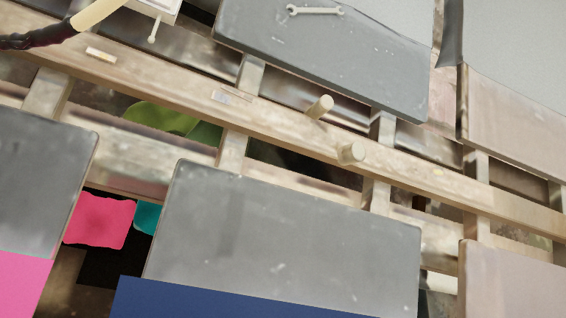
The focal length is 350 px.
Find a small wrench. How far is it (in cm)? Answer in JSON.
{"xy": [301, 9], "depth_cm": 58.9}
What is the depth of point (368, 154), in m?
0.562
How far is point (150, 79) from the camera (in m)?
0.448
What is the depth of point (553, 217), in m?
0.715
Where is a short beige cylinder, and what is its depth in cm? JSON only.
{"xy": [344, 155], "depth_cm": 52.2}
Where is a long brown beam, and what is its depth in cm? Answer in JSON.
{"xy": [473, 193], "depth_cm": 63.7}
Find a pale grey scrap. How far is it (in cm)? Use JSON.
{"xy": [224, 100], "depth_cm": 48.0}
